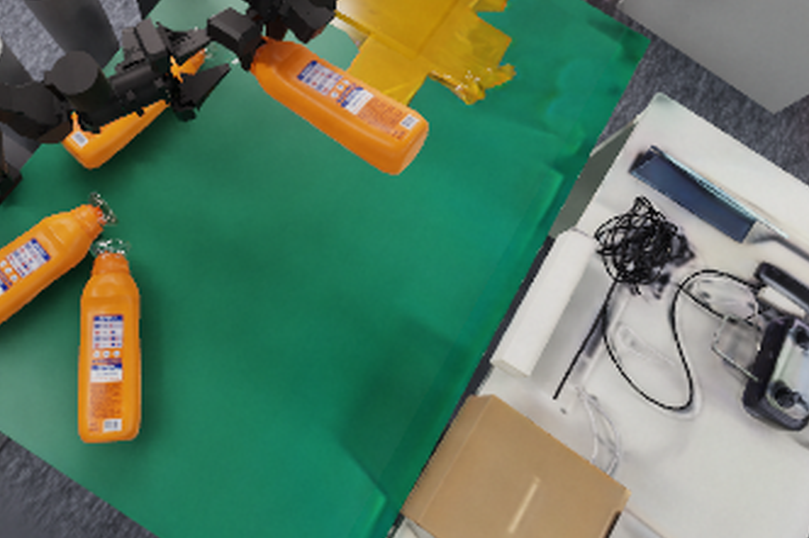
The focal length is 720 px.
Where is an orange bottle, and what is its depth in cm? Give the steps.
Position in the image: (108, 295)
Edges: (109, 256), (109, 440)
Apparent size = 440 - 256 = 184 px
Actual size ≈ 26.7 cm
Depth = focal length · actual size / apparent size = 720 · 26.7 / 184 = 104.5 cm
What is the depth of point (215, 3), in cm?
130.4
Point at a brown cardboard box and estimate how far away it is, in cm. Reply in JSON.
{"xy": [473, 475], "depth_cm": 101.8}
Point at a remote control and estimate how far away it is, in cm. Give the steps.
Position in the image: (790, 402)
Edges: (749, 413), (786, 316)
Apparent size = √((786 - 749)² + (413 - 316)²) = 104 px
Actual size ≈ 17.8 cm
Depth = focal length · actual size / apparent size = 720 · 17.8 / 104 = 123.2 cm
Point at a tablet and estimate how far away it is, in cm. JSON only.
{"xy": [727, 208], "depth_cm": 128.7}
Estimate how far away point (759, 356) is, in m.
1.24
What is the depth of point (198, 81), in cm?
104.2
